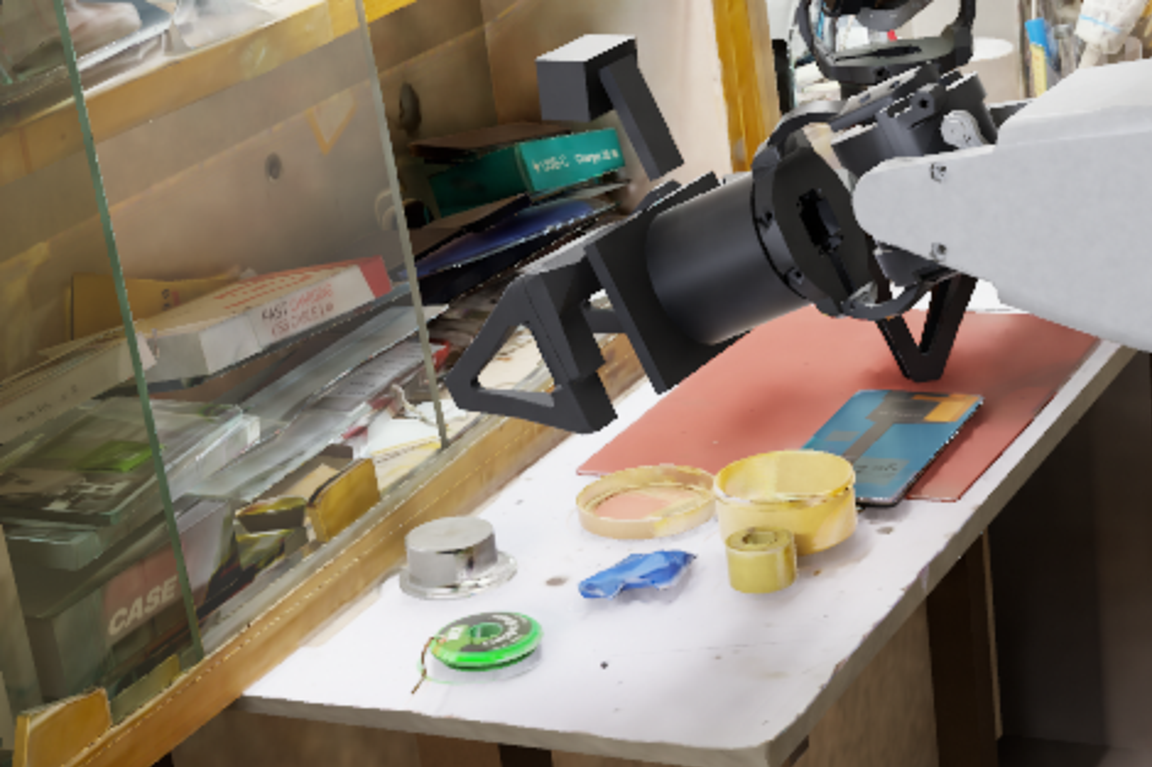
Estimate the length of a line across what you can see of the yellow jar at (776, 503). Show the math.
True size ≈ 6.1 cm
Opposite edges: (715, 503), (855, 503)
Size in the image = 855 − 715 = 140 px
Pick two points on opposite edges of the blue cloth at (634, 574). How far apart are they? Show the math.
True size ≈ 5.0 cm
Opposite edges: (576, 585), (688, 564)
Size in the image = √((688 − 576)² + (585 − 564)²) = 114 px
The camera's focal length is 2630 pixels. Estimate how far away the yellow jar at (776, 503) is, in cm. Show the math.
Depth = focal length × true size / size in the image = 2630 × 6.1 / 140 = 114.6 cm
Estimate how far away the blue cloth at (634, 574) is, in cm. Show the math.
Depth = focal length × true size / size in the image = 2630 × 5.0 / 114 = 115.4 cm
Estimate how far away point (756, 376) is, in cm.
137.2
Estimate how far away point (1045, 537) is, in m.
2.383
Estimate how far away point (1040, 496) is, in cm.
236.7
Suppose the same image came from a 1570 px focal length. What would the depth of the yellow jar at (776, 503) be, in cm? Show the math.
Depth = focal length × true size / size in the image = 1570 × 6.1 / 140 = 68.4 cm
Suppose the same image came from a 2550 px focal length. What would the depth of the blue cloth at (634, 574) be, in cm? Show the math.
Depth = focal length × true size / size in the image = 2550 × 5.0 / 114 = 111.8 cm
